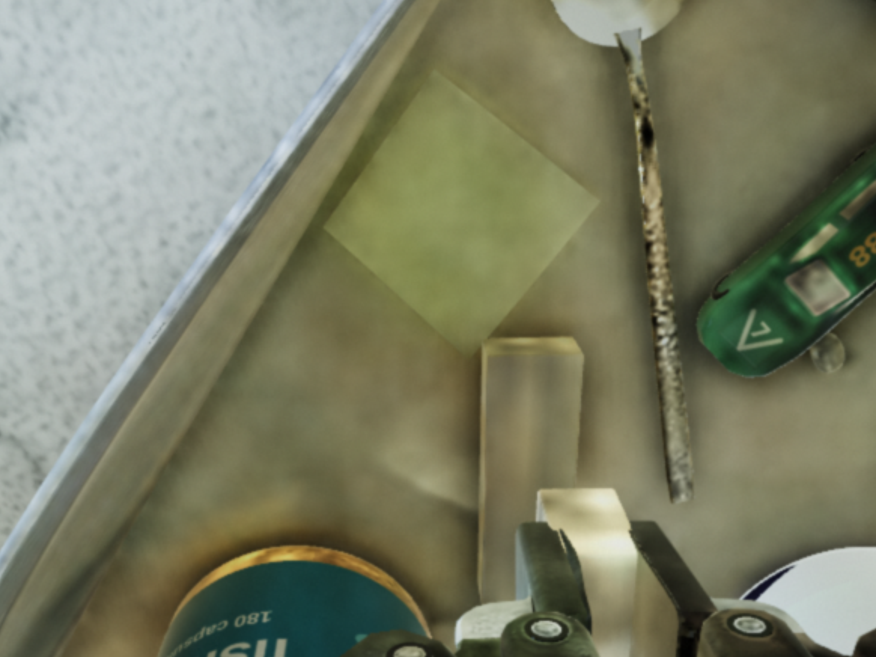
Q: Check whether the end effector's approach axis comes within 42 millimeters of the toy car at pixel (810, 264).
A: no
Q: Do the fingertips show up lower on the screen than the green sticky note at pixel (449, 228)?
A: Yes.
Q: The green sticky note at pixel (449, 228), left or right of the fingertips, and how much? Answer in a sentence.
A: I'd say 21 millimeters left.
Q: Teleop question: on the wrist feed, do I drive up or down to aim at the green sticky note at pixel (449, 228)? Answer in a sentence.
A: Go up to aim at the green sticky note at pixel (449, 228).
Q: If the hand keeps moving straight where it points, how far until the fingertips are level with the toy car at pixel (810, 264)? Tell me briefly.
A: 74 millimeters forward.
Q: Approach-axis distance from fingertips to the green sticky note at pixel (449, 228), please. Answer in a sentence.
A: That'd be 85 millimeters.
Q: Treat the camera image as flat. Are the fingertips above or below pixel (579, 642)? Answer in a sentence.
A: In the camera image, the fingertips are above pixel (579, 642).
